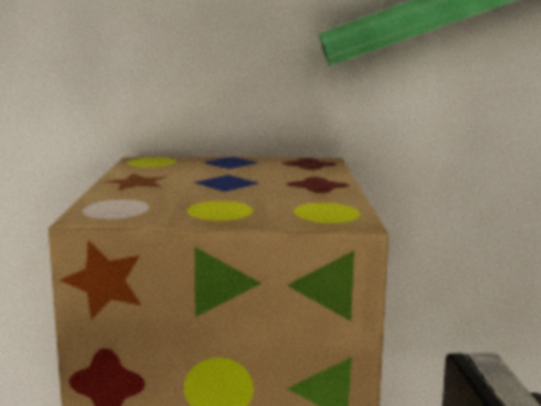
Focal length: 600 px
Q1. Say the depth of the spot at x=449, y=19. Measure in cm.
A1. Approximately 12.8 centimetres.

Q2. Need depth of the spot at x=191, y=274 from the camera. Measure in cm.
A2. Roughly 9.3 centimetres.

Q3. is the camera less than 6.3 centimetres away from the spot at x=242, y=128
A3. no

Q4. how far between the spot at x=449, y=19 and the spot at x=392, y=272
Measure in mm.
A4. 62 millimetres or so.

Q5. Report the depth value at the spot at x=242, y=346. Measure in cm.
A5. Close to 9.7 centimetres.

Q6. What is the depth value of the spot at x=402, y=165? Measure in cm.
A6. About 14.5 centimetres.

